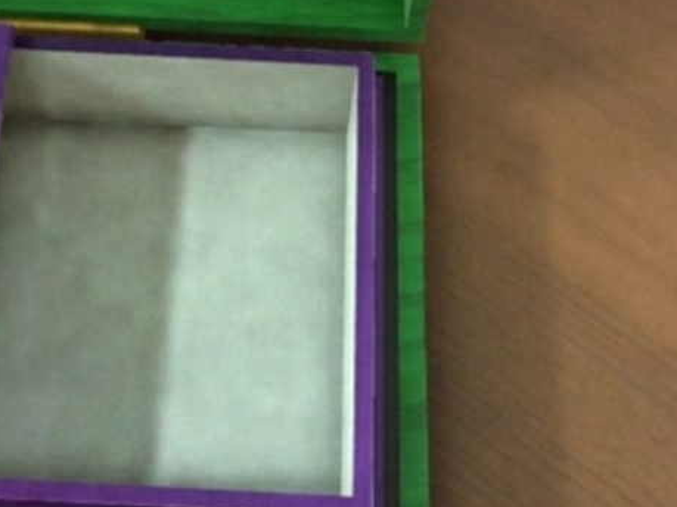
Input: Check which of point (204,450) and point (660,9) is farther from the camera.
Output: Point (660,9).
Input: point (235,487) or point (662,98) nearer to camera
Output: Point (235,487).
Input: Which is closer to the camera if you compare point (586,184) and point (370,442)?
Output: Point (370,442).
Input: depth of point (151,369)
Output: 0.158 m.
